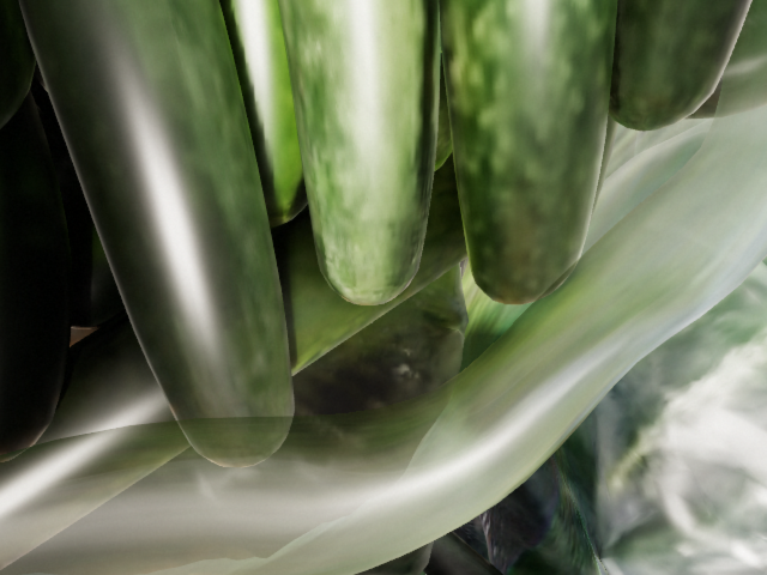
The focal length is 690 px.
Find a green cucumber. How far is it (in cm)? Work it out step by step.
Position in the image: (355, 133)
Edge pixels: (299, 152), (435, 152)
Size in pixels = 435 - 299 = 136 px
True size ≈ 3.1 cm
Distance from the camera = focal length · true size / size in pixels = 690 · 3.1 / 136 = 15.7 cm
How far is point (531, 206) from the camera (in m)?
0.154
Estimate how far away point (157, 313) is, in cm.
13.6
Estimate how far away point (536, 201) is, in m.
0.153
